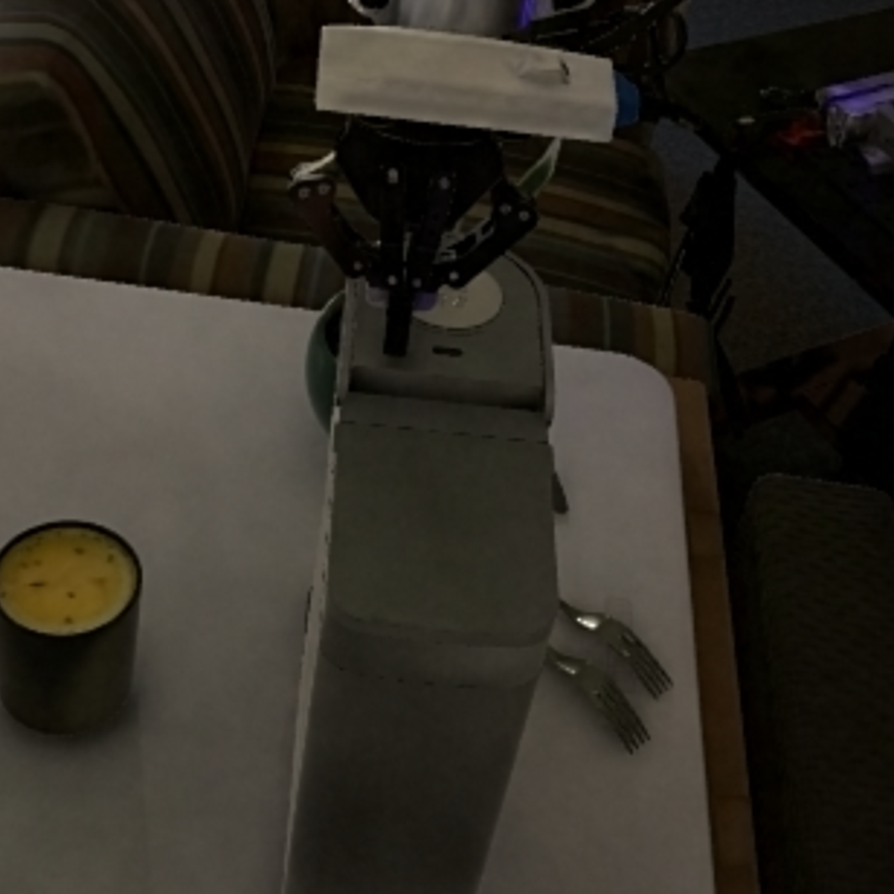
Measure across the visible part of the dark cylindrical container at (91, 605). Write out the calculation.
Real span ≈ 12.8 cm
Edges: (65, 519), (65, 733)
Apparent span = 733 - 519 = 214 px
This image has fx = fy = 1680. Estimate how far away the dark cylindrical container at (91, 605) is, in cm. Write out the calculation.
Depth = focal length · real span / apparent span = 1680 · 12.8 / 214 = 100.5 cm
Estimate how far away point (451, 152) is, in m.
0.822
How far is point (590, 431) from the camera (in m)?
1.293
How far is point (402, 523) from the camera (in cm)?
80.0
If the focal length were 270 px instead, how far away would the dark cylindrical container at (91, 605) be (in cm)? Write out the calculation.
Depth = focal length · real span / apparent span = 270 · 12.8 / 214 = 16.1 cm
